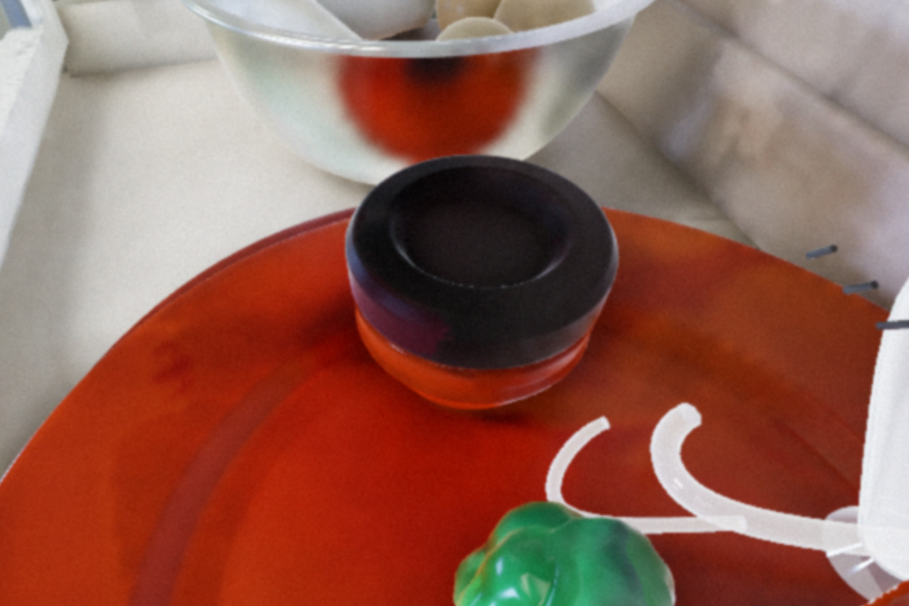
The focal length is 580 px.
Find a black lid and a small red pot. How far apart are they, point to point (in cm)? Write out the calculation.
Black lid: at (491, 260), depth: about 14.2 cm
Small red pot: at (494, 389), depth: about 13.9 cm
Difference in the image plane: about 3.1 cm
Depth difference = 14.2 - 13.9 = 0.3 cm
Total distance = sqrt(difference in the image plane^2 + depth difference^2) = sqrt(3.1^2 + 0.3^2) = 3.1 cm
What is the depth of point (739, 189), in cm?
21.6
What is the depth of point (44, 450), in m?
0.144
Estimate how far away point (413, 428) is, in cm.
15.9
